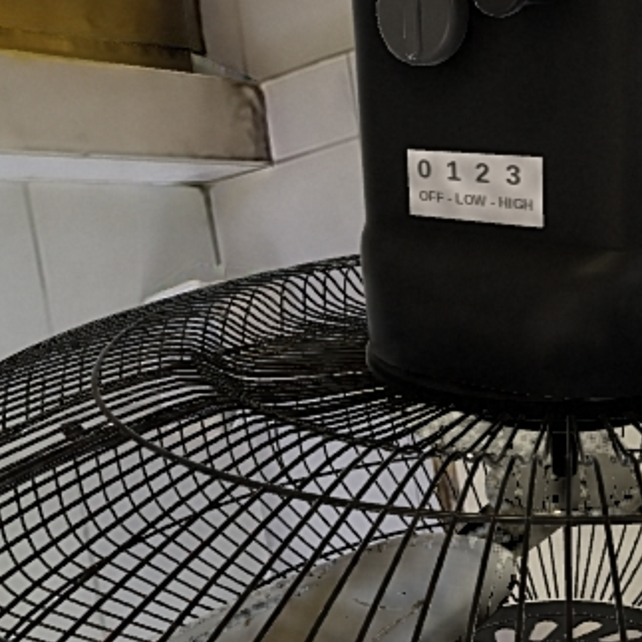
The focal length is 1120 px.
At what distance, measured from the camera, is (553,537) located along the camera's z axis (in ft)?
2.203

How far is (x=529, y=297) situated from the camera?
0.881ft

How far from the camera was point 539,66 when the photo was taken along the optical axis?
26.3 centimetres

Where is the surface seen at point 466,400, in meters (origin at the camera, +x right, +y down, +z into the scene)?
(0.037, 0.020, 0.282)

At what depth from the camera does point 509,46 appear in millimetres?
268

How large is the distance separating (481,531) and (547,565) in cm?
37.2

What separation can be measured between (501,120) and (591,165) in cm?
2.7

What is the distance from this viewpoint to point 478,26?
27.3cm

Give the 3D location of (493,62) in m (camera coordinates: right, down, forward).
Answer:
(0.042, -0.062, 0.272)

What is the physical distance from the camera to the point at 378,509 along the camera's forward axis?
0.212 metres

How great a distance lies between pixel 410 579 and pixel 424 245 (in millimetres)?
90

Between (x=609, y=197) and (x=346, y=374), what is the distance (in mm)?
94

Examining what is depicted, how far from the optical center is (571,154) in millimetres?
262

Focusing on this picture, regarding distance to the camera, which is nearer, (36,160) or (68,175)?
(36,160)

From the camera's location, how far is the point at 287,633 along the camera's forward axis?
288 millimetres
